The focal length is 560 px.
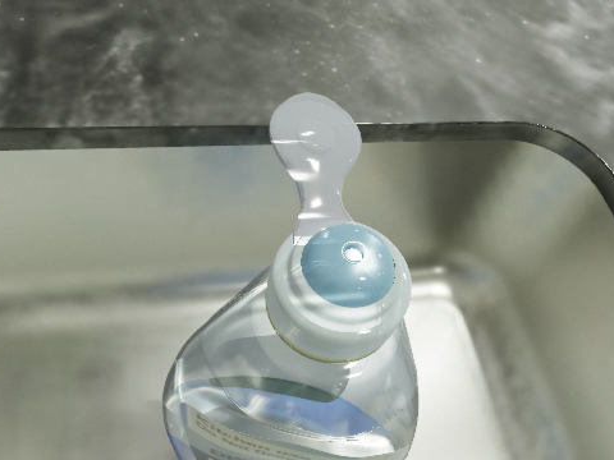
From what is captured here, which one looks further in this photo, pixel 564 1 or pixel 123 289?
pixel 564 1

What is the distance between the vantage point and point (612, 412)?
0.963 feet

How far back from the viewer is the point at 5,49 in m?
0.273

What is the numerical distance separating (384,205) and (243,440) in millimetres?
182

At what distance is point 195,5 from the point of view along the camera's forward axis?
1.032ft

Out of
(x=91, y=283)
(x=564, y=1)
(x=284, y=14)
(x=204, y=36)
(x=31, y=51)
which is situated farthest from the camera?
(x=564, y=1)

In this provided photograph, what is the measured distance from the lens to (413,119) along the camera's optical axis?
0.942 ft

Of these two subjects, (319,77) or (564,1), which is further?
(564,1)

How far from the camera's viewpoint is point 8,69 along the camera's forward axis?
26.6 cm

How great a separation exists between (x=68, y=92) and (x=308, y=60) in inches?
4.80

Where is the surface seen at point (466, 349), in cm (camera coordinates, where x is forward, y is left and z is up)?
(37.6, -10.7, -8.0)

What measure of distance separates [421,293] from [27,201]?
0.835ft

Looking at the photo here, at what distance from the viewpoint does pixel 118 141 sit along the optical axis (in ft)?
0.858

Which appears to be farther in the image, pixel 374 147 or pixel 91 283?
pixel 91 283

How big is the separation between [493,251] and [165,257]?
0.704ft

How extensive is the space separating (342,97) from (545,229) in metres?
0.151

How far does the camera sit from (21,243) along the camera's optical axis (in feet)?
1.021

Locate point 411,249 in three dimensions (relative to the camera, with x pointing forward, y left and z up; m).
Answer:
(0.386, -0.072, -0.014)

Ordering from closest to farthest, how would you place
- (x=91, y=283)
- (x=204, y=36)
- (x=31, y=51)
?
(x=31, y=51) < (x=204, y=36) < (x=91, y=283)

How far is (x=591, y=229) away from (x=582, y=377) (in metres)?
0.084

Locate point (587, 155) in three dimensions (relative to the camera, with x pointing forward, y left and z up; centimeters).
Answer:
(29.6, -14.9, 4.0)

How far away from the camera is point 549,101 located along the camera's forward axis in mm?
312

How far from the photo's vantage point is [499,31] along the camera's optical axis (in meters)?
0.345
